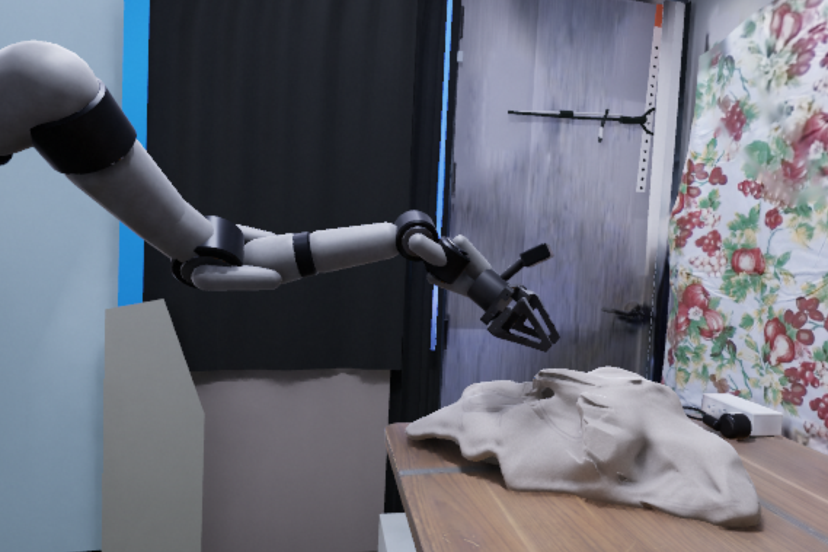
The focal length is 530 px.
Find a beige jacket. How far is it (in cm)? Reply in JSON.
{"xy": [642, 453], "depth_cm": 71.8}
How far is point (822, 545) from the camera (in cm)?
60.9
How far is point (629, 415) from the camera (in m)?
0.711
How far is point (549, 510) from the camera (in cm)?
65.7
